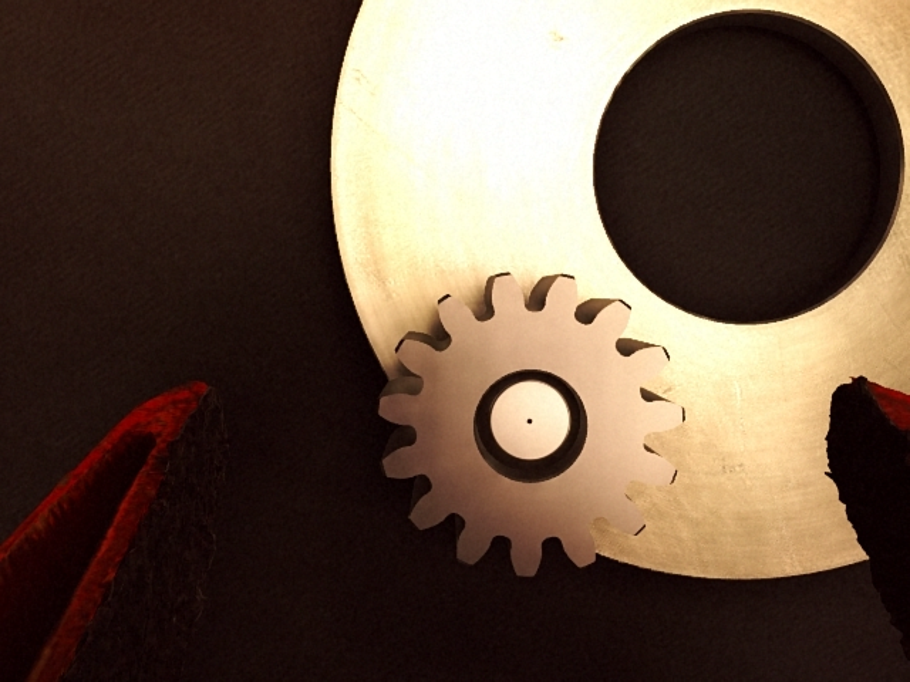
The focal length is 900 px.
pixel column 677, row 341 left/right of gripper = right
fingertip plane to pixel column 542, row 0 = 2.9 in
forward distance from fingertips along the gripper's pointing direction to pixel column 677, row 341 = 1.8 in
pixel column 846, row 87 left or right of hand = right
pixel column 542, row 0 offset left or right of the fingertips = right by 0.3 in
pixel column 846, row 87 depth along approach from the jaw tips = 2.9 in
